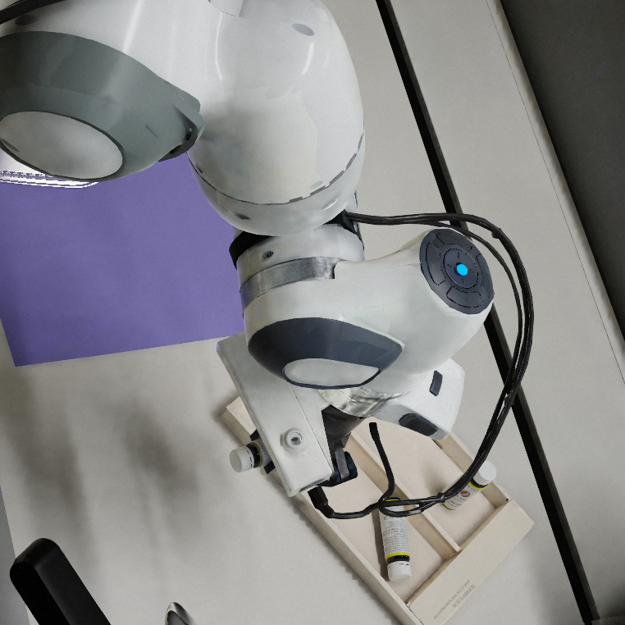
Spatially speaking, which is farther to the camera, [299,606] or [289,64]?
[299,606]

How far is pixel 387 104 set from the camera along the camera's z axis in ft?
6.506

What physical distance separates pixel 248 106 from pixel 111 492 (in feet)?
2.335

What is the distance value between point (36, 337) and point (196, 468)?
7.60 inches

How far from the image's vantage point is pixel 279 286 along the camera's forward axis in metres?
1.274

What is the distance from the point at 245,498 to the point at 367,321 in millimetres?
444

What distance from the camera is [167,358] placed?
1711mm

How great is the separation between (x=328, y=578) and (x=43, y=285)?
0.386 meters

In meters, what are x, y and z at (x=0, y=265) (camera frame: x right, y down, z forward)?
(-0.294, -0.044, 1.680)

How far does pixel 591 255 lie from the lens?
6.580 ft

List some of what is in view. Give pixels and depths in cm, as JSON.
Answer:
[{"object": "bottle", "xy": [397, 532], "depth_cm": 169.6}]

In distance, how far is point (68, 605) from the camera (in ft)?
3.804

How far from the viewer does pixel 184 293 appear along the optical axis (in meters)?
1.752

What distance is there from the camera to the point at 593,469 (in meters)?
1.867

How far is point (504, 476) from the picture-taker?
1812 millimetres

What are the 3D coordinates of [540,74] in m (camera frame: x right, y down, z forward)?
(0.266, -0.278, 2.079)

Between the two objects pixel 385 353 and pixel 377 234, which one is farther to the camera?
pixel 377 234

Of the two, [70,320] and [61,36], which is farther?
[70,320]
